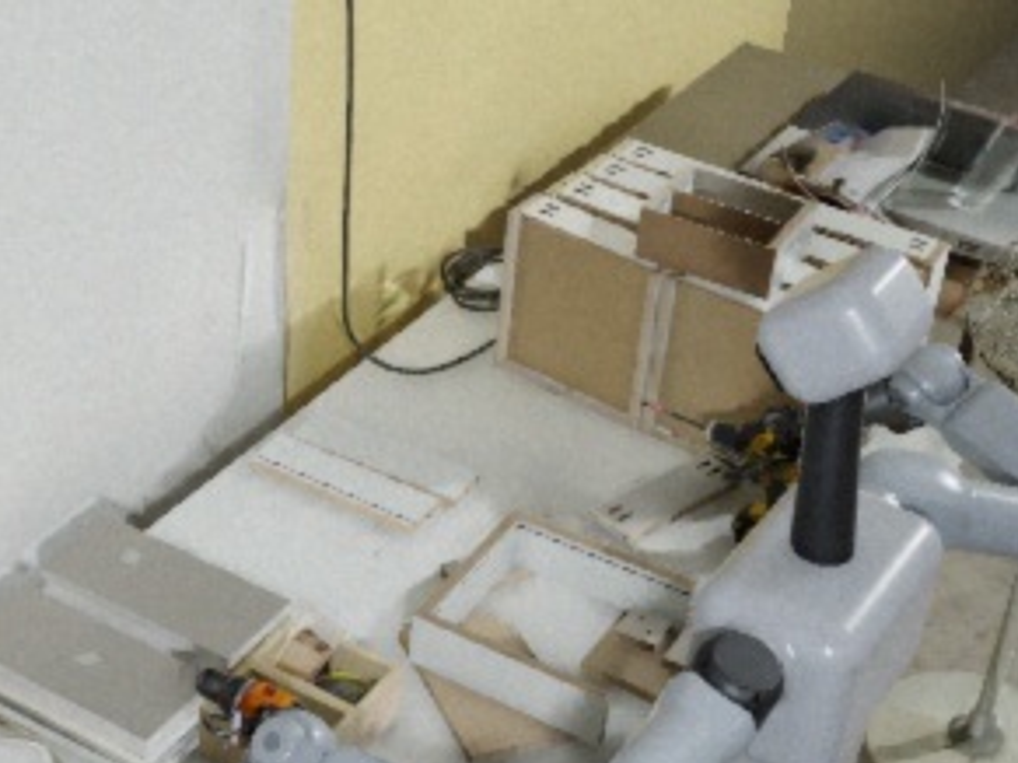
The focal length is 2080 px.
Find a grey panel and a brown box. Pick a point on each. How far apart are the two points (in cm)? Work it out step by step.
Grey panel: pixel (110, 680), depth ≈ 271.3 cm
Brown box: pixel (687, 239), depth ≈ 315.5 cm
Difference in the image plane ≈ 103.6 cm
Depth difference = 315.5 - 271.3 = 44.2 cm
Straight-line distance = sqrt(difference in the image plane^2 + depth difference^2) = sqrt(103.6^2 + 44.2^2) = 112.6 cm
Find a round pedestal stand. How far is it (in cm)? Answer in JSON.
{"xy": [960, 757], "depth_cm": 399.5}
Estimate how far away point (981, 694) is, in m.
3.97
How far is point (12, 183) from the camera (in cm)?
275.4
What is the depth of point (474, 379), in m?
3.46
